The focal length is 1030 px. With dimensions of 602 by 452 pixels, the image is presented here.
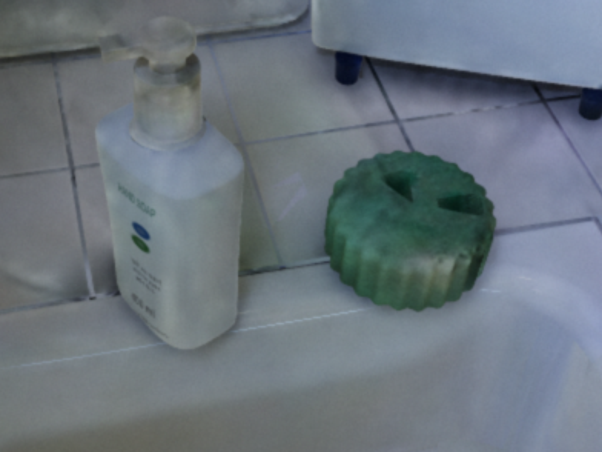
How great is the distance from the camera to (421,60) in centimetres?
73.0

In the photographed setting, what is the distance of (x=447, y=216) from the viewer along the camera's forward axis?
0.602 m

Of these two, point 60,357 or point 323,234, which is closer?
point 60,357

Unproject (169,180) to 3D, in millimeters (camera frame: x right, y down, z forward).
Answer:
(-62, -21, 482)

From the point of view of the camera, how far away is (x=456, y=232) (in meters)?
0.594

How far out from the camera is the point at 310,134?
2.321ft

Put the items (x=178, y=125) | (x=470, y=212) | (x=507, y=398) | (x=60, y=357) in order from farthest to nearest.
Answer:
(x=507, y=398) > (x=470, y=212) > (x=60, y=357) > (x=178, y=125)

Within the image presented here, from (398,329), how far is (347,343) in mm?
33

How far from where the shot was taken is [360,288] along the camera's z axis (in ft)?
1.981

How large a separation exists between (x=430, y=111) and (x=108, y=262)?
25.7 cm

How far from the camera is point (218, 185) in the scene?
488 millimetres

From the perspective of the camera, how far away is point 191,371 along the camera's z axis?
61.5 centimetres

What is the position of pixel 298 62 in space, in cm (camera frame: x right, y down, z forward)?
(-0.2, -12.1, 75.8)

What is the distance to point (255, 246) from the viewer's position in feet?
2.086

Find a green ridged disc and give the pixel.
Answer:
(395, 206)

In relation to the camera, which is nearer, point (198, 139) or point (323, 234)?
point (198, 139)

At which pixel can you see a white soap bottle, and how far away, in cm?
(172, 216), 49.2 cm

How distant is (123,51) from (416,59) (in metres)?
0.326

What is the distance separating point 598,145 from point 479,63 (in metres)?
0.100
